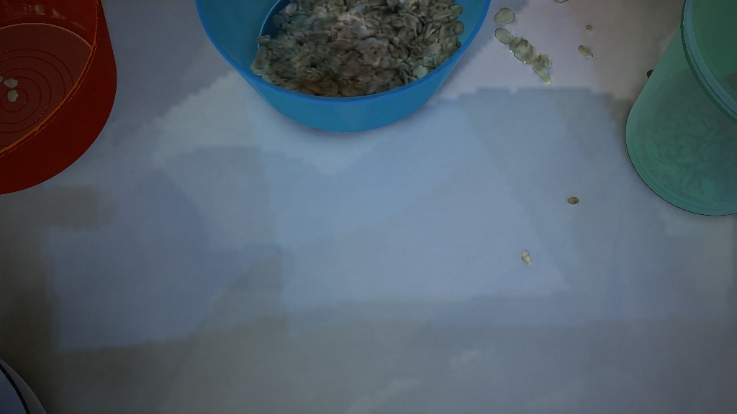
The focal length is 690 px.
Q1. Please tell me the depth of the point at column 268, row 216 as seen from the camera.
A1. 290 millimetres

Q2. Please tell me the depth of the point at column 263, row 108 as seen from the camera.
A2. 308 millimetres

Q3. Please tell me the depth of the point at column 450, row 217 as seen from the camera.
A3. 288 millimetres

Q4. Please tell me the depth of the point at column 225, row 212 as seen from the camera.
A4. 291 millimetres

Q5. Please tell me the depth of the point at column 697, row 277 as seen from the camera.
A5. 280 millimetres

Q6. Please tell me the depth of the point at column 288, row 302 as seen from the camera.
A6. 277 millimetres

